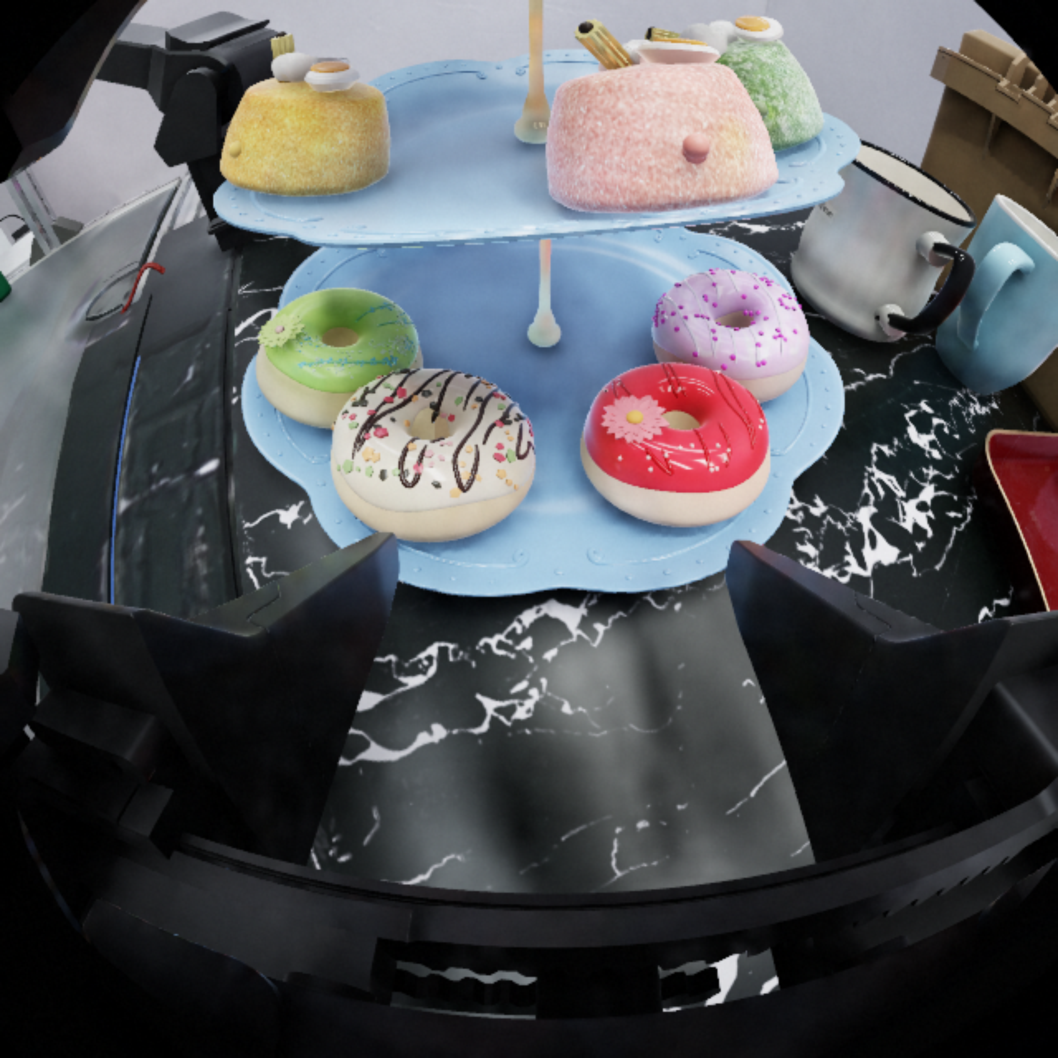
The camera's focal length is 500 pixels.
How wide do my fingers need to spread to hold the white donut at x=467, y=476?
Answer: Just about 6.3 cm.
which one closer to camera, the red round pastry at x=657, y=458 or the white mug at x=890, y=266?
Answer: The red round pastry is closer to the camera.
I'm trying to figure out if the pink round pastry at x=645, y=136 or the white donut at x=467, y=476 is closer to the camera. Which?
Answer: Pretty sure it's the pink round pastry.
